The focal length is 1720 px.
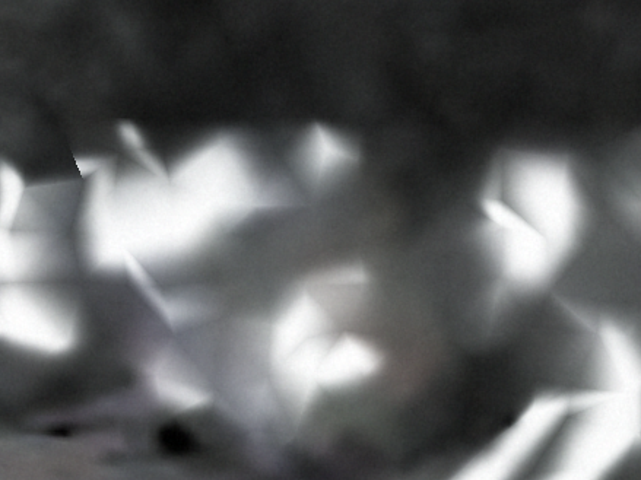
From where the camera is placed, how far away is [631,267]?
5.71 inches

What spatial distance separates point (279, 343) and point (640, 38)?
39 millimetres

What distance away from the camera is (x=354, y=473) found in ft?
0.493

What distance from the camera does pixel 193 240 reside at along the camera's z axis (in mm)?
142

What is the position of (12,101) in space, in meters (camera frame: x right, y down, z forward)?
(-0.025, -0.011, 0.140)

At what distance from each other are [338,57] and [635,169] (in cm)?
2.7

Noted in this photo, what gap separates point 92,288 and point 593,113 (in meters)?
0.044

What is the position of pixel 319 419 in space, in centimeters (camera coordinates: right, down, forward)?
(0.0, 1.5, 14.7)

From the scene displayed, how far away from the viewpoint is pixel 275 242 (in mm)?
143

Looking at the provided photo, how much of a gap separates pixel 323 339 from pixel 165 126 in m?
0.023

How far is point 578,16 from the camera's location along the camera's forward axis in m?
0.138

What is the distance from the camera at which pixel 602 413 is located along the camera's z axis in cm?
14.8

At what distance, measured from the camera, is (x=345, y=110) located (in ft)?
0.459

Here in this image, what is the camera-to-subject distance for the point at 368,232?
14.4cm

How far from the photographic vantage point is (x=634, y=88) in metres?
0.140

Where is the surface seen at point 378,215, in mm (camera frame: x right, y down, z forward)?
(5, -2, 143)

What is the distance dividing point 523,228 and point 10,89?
0.044m
